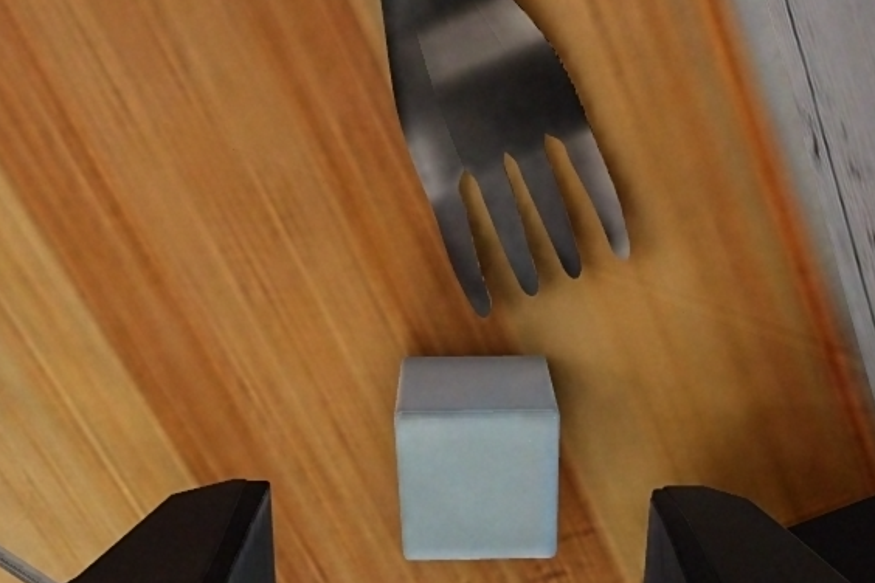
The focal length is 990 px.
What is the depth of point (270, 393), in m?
0.165
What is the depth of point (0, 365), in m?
0.164
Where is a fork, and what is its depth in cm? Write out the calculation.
Pixel: (436, 10)
Edges: (394, 97), (547, 40)
Size in pixels = sqrt((547 - 394)^2 + (97 - 40)^2) = 163 px
True size ≈ 2.3 cm
Depth = focal length * true size / size in pixels = 990 * 2.3 / 163 = 14.0 cm
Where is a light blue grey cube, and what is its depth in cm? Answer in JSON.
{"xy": [495, 414], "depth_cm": 14.0}
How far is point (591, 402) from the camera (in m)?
0.165
